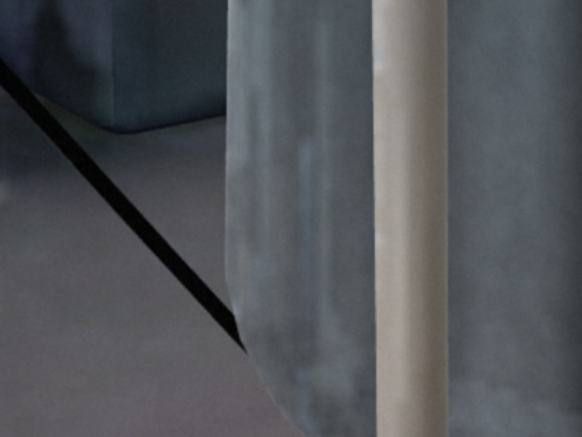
Input: I'd like the distance from the camera to the white rod at [416, 168].
A) 24.6 cm
B) 41.2 cm
C) 14.6 cm
Output: B
Input: What distance is the spot at pixel [494, 28] from the camera at?
A) 21.6 cm
B) 43.7 cm
Output: B
Input: What distance is the spot at pixel [311, 129] from the camera at?
A) 30.4 cm
B) 46.3 cm
Output: B
Input: Along the viewing direction, how far away is the spot at pixel [339, 320]?
A) 78.2 cm
B) 46.9 cm
C) 28.2 cm
Output: B
Input: Based on this photo, what's the distance between the spot at pixel [407, 240] and the white rod at [416, 168]?
Output: 1.0 cm
Input: Say the depth of the spot at pixel [444, 401].
A) 42.5 cm
B) 22.7 cm
Output: A
Input: How far is it from the spot at pixel [332, 102] over to the spot at pixel [494, 28]?
A) 3.2 cm
B) 10.8 cm
C) 5.9 cm
Output: A
